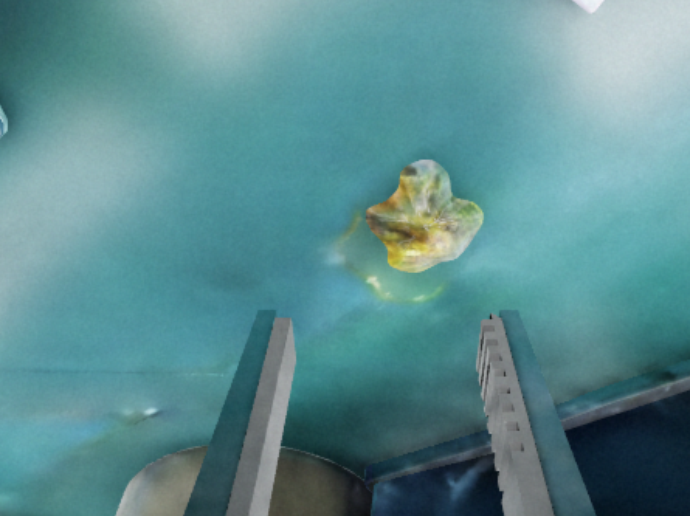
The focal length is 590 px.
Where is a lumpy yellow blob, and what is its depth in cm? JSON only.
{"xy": [402, 220], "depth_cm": 11.9}
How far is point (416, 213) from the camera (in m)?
0.12
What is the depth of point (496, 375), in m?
0.10
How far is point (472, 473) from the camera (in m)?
0.16
